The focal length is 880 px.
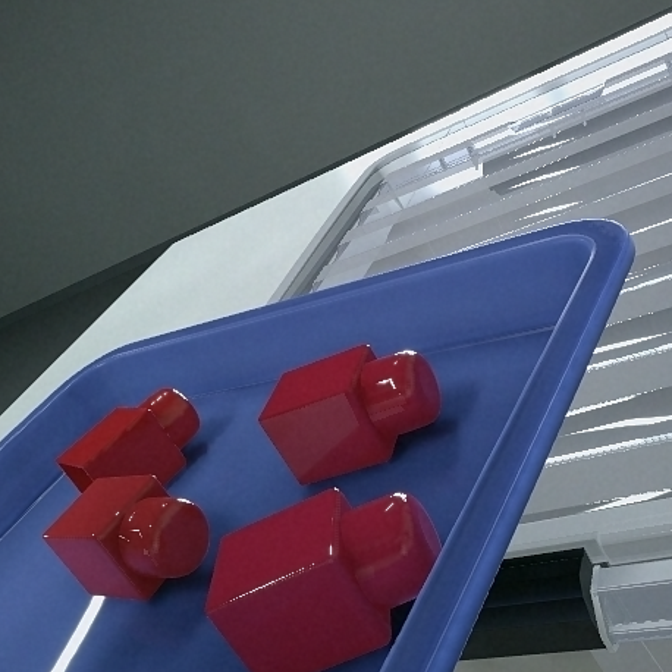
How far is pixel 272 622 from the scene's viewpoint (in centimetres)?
22.3

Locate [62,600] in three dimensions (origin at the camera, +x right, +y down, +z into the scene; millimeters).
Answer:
(-106, 103, 342)

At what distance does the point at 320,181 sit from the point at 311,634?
171.2 cm

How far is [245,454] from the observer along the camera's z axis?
0.37m

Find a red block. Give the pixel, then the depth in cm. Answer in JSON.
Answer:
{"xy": [280, 624], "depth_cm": 22.3}

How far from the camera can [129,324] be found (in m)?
1.67

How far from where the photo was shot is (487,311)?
34.3 cm

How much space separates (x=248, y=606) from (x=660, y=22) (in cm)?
157.5

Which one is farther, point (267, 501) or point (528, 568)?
point (267, 501)

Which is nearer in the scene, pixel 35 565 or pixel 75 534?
pixel 75 534

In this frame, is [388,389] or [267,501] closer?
[388,389]

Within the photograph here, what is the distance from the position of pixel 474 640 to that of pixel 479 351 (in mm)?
107

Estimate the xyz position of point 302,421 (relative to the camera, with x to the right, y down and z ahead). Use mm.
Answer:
(-11, 29, 303)

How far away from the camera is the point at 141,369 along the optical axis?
47.9 cm

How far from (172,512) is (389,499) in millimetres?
97

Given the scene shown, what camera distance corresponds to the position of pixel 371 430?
298mm

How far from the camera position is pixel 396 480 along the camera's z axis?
0.29 metres

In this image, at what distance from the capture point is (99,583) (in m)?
0.32
